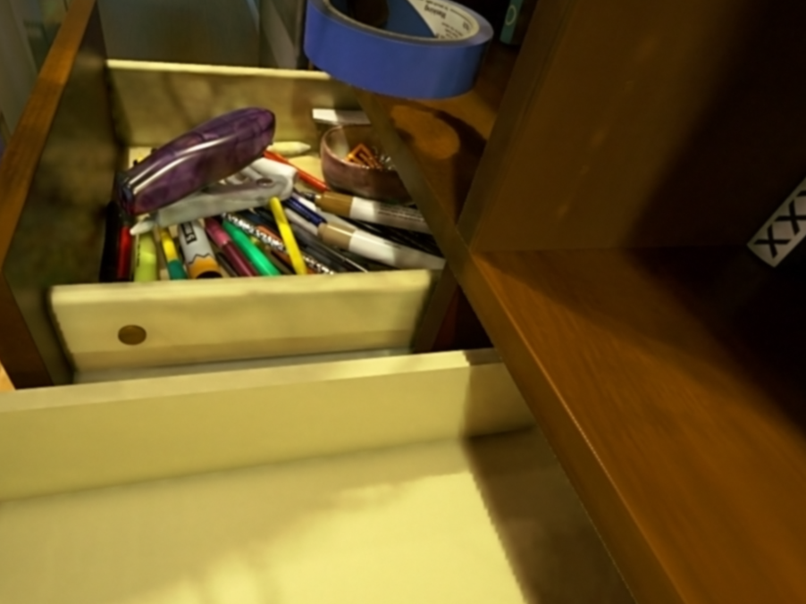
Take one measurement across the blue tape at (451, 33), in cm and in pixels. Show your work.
True size ≈ 9.1 cm
Edge pixels: (305, 23), (485, 59)
Size in pixels = √((485 - 305)² + (59 - 23)²) = 184 px
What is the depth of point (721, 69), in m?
0.18
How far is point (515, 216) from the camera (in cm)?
20.8
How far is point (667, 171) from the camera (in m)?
0.21
